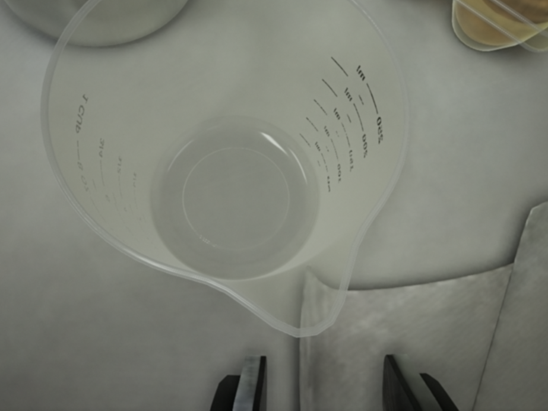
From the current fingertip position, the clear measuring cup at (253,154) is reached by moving 26 mm to the left, 74 mm up and 45 mm forward.
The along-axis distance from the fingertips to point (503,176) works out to 54 mm.
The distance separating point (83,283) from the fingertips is 95 mm.
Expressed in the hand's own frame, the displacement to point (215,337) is 39 mm to the left, 6 mm up and 21 mm forward.
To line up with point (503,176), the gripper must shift right.
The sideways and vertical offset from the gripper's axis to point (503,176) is 83 mm to the right and 65 mm up.
